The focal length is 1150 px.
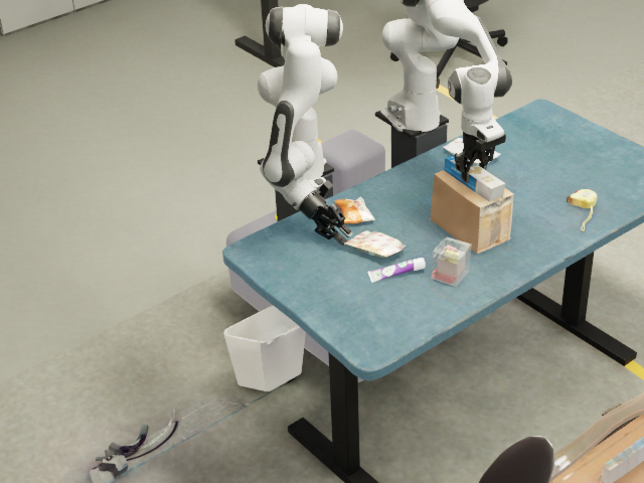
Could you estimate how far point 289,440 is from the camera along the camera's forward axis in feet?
12.615

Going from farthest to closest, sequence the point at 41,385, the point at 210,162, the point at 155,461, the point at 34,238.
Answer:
the point at 210,162 → the point at 34,238 → the point at 41,385 → the point at 155,461

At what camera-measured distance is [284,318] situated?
4064mm

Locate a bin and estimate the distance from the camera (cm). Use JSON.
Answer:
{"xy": [260, 356], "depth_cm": 392.0}

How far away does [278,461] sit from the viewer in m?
3.770

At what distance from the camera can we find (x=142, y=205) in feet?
16.445

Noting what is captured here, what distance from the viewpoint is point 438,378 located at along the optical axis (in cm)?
405.8

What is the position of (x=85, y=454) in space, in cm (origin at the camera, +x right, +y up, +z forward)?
(-79.1, -71.1, 382.8)

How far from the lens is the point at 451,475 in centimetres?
369.2

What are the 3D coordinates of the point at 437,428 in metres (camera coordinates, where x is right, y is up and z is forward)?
(0.388, -0.629, 3.864)

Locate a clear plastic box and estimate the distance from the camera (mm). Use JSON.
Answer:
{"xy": [446, 270], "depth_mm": 3257}

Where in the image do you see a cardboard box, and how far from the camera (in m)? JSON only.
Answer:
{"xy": [454, 196], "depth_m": 3.396}

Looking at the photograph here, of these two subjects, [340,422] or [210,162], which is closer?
[340,422]

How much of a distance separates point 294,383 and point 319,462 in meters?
0.387

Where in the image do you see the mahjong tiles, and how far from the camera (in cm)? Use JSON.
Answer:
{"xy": [635, 456], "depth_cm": 267.2}

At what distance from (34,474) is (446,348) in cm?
150.6

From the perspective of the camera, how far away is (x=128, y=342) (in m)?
4.279

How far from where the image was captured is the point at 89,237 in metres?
4.832

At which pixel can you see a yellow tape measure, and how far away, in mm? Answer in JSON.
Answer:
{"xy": [579, 197], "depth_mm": 3549}

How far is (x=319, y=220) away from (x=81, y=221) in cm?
181.0

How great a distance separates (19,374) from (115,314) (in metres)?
0.444

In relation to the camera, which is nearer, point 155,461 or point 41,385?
point 155,461
